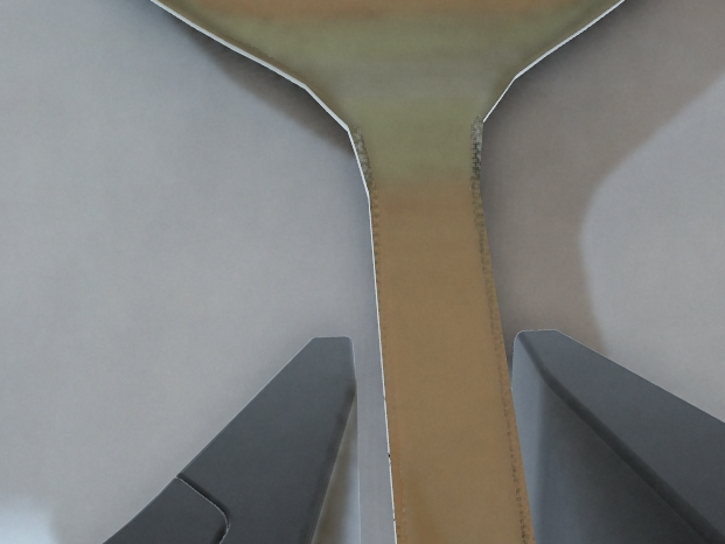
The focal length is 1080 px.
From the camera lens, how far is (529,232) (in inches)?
5.48

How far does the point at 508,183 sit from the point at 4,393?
69mm

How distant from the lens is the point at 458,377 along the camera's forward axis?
0.318 ft

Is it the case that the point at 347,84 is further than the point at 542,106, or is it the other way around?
the point at 542,106

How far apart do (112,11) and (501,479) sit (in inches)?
3.37

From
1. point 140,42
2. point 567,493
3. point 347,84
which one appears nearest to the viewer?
point 567,493

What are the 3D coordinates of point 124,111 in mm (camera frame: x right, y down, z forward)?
(-31, -21, 140)

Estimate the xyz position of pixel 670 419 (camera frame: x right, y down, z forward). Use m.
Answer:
(0.023, 0.011, 0.082)

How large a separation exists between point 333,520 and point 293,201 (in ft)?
0.223

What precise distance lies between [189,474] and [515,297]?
0.235 feet

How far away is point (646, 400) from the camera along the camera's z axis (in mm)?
86

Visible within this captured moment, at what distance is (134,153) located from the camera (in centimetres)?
13.9

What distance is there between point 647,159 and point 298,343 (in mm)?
51

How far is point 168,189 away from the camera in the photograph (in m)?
0.138

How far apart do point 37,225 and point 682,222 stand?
0.271ft

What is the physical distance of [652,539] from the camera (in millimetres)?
73

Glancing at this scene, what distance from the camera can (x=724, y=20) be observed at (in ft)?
0.478

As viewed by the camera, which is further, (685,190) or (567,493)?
(685,190)

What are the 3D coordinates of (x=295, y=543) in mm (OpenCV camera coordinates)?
(-4, 16, 64)

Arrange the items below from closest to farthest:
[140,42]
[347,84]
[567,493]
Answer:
[567,493] < [347,84] < [140,42]

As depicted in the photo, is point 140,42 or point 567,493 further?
point 140,42

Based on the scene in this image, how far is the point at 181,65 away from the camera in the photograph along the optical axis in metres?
0.141

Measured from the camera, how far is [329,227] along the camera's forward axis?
0.138m
